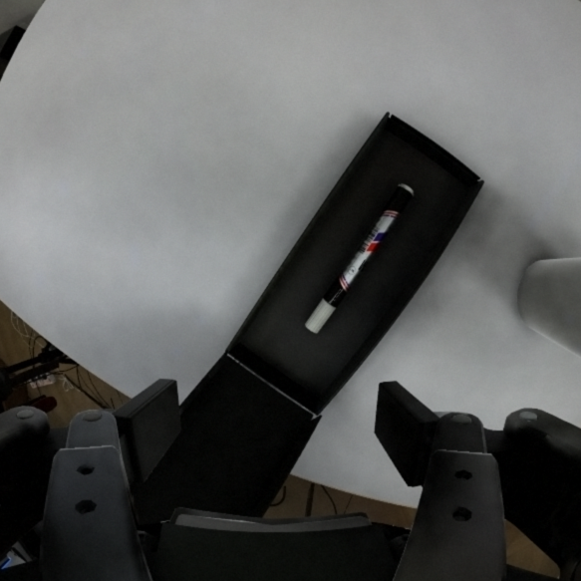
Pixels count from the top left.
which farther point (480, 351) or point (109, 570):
point (480, 351)
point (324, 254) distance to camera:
25.3cm
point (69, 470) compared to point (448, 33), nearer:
point (69, 470)
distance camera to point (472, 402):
24.5cm
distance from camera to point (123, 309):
29.7cm
